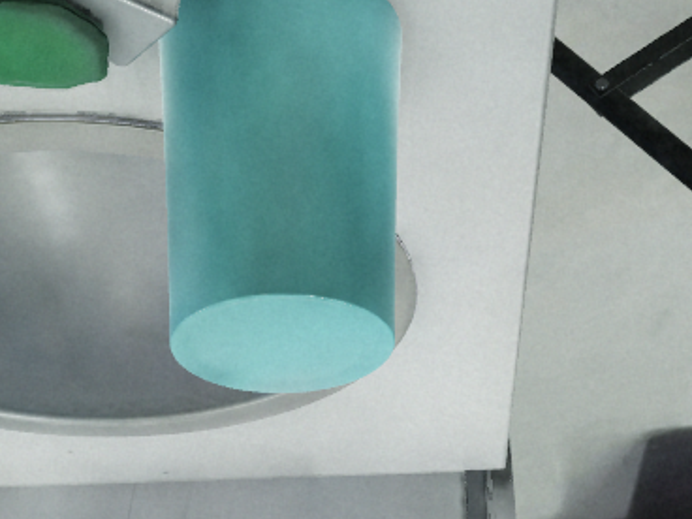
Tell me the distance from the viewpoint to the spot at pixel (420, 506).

Its depth is about 52.1 centimeters.

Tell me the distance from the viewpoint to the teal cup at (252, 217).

Its depth is about 28.4 centimeters.

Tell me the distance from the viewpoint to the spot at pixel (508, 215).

Its depth is about 38.9 centimeters.

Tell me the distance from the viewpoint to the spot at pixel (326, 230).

Its depth is about 28.4 centimeters.

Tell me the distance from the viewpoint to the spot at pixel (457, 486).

Its depth is about 52.4 centimeters.

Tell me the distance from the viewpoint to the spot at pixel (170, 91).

Its depth is about 30.9 centimeters.

